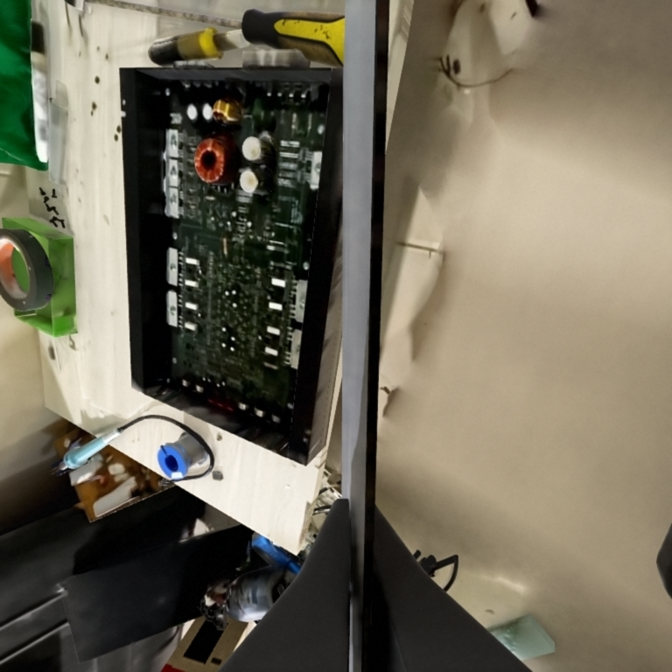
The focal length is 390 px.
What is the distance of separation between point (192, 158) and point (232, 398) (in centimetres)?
24.9

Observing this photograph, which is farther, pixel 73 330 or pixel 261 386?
pixel 73 330

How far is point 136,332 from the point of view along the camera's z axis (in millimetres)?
441

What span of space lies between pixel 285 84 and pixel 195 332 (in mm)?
259

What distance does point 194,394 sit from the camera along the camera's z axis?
461 mm

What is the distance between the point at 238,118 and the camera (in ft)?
1.132

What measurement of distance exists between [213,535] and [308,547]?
18.5cm

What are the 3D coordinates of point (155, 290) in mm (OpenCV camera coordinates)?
(-202, -50, 438)

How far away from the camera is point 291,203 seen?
1.135 ft

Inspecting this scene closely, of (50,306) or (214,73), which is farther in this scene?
(50,306)

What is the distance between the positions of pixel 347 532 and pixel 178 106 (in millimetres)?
423

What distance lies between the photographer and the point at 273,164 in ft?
1.130

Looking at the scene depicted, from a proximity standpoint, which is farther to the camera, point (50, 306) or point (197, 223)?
point (50, 306)

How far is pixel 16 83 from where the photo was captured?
0.458 m

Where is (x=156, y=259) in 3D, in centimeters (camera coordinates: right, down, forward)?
(-19.6, -8.4, 42.8)

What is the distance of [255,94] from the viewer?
1.103 ft

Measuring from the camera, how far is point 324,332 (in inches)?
13.15

